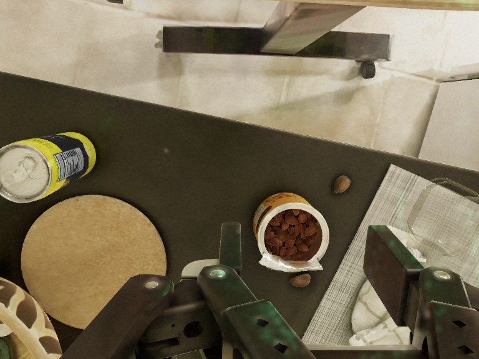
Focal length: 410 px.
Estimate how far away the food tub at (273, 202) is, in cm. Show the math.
Actual span ≈ 9.9 cm
Edge pixels: (290, 193), (290, 272)
Apparent span = 272 - 193 = 79 px
Distance from the camera = focal length × actual span / apparent span = 410 × 9.9 / 79 = 51.4 cm
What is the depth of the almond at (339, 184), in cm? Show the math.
Actual span ≈ 2.6 cm
Edge pixels: (333, 191), (347, 177)
Apparent span = √((347 - 333)² + (191 - 177)²) = 20 px
Distance from the camera = focal length × actual span / apparent span = 410 × 2.6 / 20 = 53.3 cm
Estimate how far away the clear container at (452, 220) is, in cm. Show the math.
Actual span ≈ 9.0 cm
Edge pixels: (430, 250), (462, 185)
Apparent span = √((462 - 430)² + (250 - 185)²) = 72 px
Distance from the camera = focal length × actual span / apparent span = 410 × 9.0 / 72 = 51.2 cm
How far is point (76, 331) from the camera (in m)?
0.553
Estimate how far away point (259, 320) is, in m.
0.093
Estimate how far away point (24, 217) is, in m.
0.521
